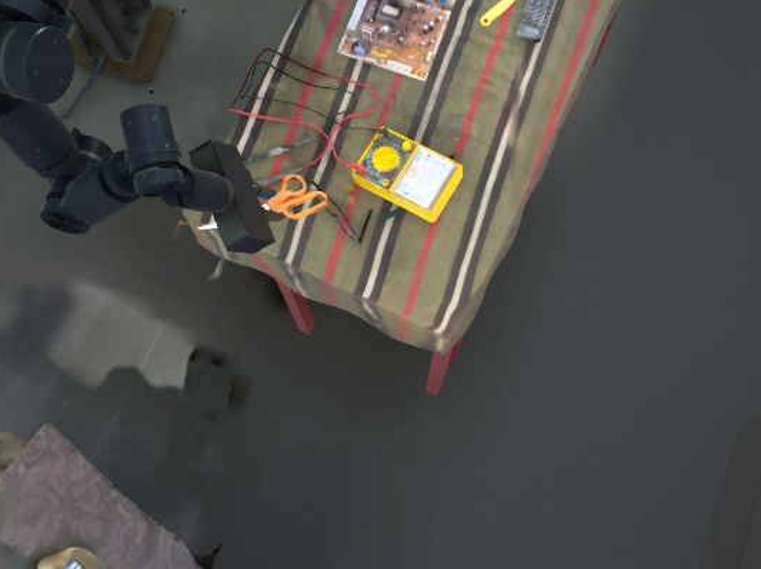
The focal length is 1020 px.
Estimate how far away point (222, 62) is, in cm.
214.8
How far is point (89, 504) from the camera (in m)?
1.97
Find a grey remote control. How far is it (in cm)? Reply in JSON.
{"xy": [530, 20], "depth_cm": 174.8}
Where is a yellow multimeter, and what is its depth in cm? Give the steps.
Position in the image: (403, 166)
Opposite edges: (364, 151), (450, 196)
Size in the image = sqrt((450 - 364)^2 + (196 - 151)^2) = 97 px
Real size: about 16.1 cm
Depth = focal length * real size / size in the image = 1020 * 16.1 / 97 = 169.3 cm
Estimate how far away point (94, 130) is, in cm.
211.5
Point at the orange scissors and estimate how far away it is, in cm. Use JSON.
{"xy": [281, 200], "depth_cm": 162.0}
